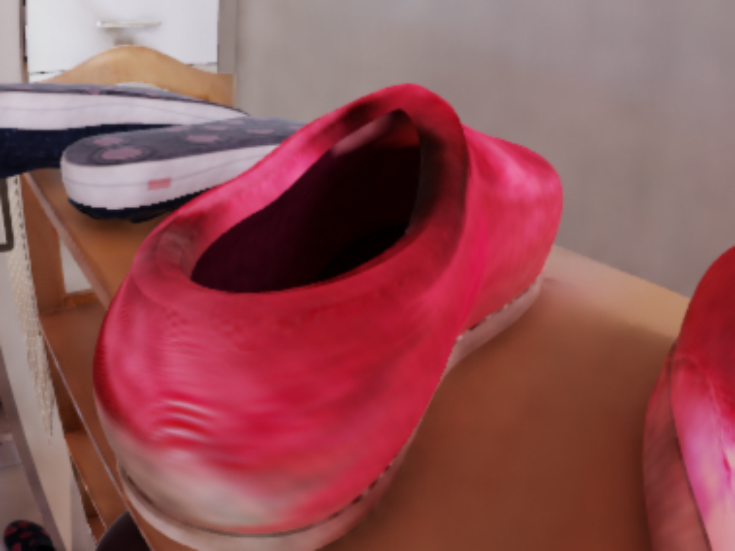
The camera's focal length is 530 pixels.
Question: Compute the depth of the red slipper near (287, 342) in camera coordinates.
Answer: Approx. 9.4 cm.

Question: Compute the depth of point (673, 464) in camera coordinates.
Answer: Approx. 12.5 cm.

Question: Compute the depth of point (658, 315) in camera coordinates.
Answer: Approx. 24.9 cm.

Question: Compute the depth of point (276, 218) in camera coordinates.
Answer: Approx. 17.8 cm.

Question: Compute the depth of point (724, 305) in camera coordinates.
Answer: Approx. 11.8 cm.

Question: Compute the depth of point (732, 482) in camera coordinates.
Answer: Approx. 9.1 cm.

